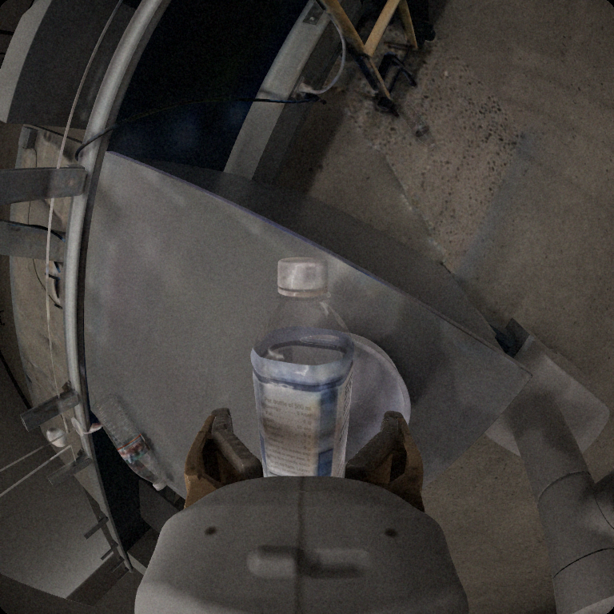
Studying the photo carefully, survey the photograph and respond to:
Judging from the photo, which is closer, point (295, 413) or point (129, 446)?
point (295, 413)

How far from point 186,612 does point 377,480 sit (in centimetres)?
10.8

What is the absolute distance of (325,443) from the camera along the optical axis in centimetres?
17.7

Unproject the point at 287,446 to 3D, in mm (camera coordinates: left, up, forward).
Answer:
(13, -92, 180)

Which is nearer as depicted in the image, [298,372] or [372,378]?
[298,372]

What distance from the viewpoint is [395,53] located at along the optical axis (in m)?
0.805

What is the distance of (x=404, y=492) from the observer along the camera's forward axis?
0.095 meters

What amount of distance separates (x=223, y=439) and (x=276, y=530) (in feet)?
0.269

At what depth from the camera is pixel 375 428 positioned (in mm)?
257

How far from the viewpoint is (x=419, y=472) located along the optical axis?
9.8 centimetres

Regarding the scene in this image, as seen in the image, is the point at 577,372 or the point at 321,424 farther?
the point at 577,372

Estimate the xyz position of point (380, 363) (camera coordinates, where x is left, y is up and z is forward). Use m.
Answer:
(-0.068, -0.053, 0.268)

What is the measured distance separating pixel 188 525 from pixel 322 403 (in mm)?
116

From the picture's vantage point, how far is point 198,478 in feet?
0.321

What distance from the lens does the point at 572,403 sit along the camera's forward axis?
2.210ft

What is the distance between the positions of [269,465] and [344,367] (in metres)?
0.098

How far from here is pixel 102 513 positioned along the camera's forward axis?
96.4cm

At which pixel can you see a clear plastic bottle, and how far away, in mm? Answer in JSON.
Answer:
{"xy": [128, 434], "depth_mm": 453}
